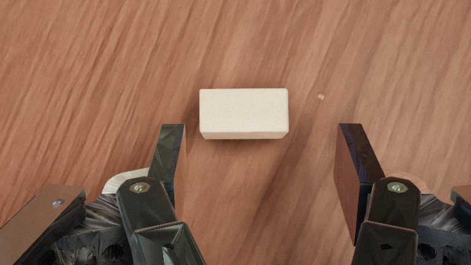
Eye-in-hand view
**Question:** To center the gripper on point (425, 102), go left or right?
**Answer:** For point (425, 102), it's right.

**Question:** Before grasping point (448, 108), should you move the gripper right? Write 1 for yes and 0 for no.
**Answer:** 1

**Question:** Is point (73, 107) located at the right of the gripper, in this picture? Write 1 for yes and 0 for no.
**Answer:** 0

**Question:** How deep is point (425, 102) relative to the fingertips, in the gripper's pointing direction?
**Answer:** 3 centimetres from the fingertips.

